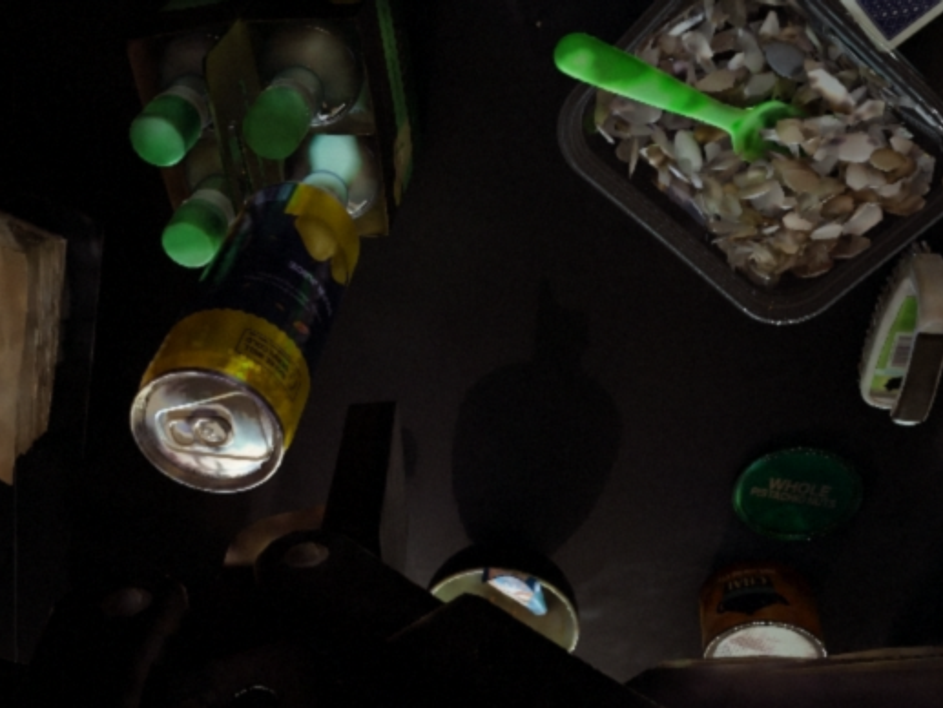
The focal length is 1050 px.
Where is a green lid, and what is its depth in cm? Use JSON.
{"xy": [777, 502], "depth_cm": 73.5}
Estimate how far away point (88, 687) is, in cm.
9.6
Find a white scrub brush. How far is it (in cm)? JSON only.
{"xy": [901, 342], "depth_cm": 62.2}
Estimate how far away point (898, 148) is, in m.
0.532
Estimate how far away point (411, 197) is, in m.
0.640
